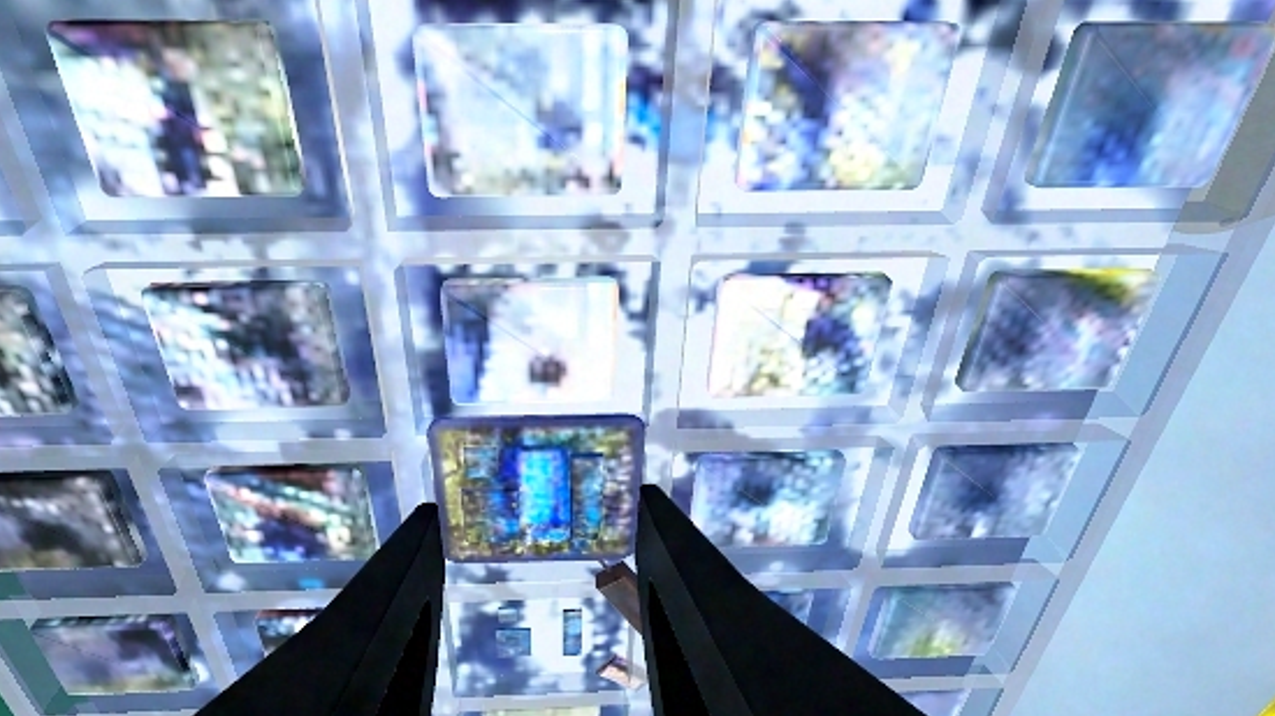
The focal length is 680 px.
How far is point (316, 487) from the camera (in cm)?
14.2
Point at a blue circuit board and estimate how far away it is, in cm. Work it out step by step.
Position in the image: (578, 464)
Endpoints: (440, 519), (637, 523)
Apparent size = √((637 − 440)² + (523 − 519)²) = 197 px
Physical size ≈ 3.2 cm
Depth = focal length × physical size ÷ apparent size = 680 × 3.2 ÷ 197 = 11.0 cm
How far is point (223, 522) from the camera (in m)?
0.14
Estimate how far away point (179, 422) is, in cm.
13.6
